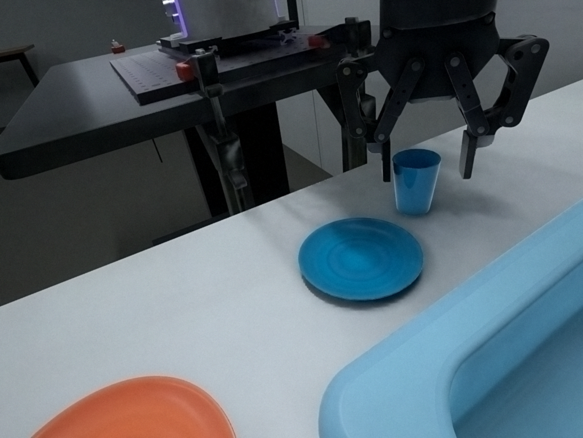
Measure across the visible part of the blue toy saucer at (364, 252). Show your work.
Actual span: about 9.8 cm
Edge pixels: (298, 258), (423, 258)
Span in pixels = 423 - 298 = 125 px
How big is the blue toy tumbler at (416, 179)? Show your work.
Actual span: about 6.3 cm
Edge pixels: (416, 148), (416, 215)
Span in pixels = 215 - 148 = 67 px
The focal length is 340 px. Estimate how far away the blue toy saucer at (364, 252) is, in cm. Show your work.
Distance from the camera = focal length * actual span / span in pixels = 340 * 9.8 / 125 = 26.7 cm
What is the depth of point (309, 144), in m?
1.91
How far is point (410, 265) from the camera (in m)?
0.26
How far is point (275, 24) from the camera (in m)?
0.50
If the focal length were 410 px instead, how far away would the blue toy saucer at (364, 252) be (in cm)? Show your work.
Distance from the camera = focal length * actual span / span in pixels = 410 * 9.8 / 125 = 32.1 cm
